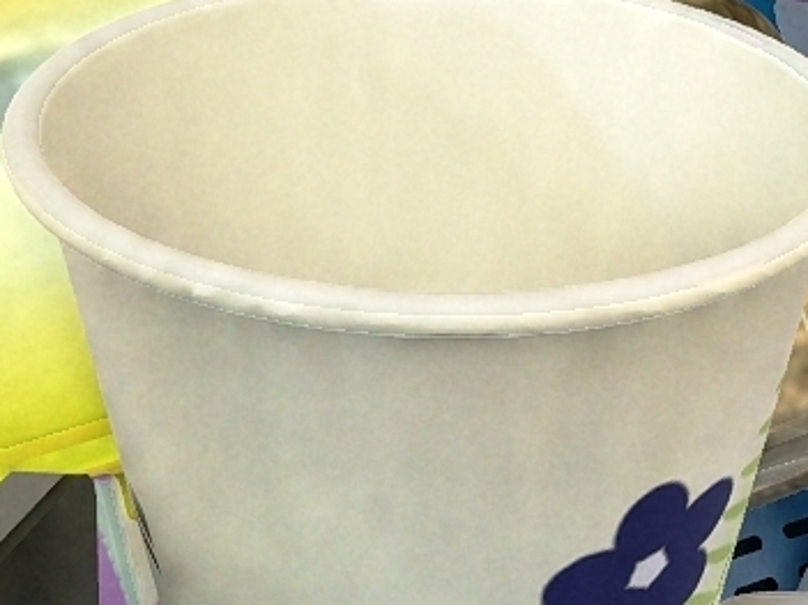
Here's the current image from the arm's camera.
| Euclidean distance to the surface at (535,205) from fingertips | 44 mm. |
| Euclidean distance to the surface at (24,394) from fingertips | 68 mm. |
